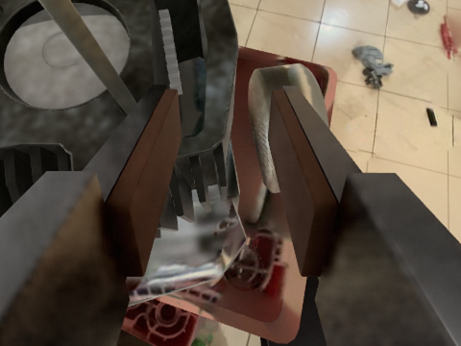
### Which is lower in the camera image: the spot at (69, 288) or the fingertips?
The spot at (69, 288) is lower in the camera image.

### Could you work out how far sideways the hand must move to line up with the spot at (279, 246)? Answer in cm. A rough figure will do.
It comes to 5 cm right.

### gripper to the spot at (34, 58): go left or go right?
Left for the spot at (34, 58).

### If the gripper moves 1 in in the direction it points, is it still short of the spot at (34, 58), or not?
Yep

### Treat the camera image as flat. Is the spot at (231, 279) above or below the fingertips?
The spot at (231, 279) appears below the fingertips in the camera image.

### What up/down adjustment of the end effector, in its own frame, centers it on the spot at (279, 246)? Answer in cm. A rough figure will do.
Move the gripper 17 cm down.

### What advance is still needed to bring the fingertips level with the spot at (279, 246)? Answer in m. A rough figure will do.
0.11 m along the approach axis.

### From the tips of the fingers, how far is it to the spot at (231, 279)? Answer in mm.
That's about 207 mm.

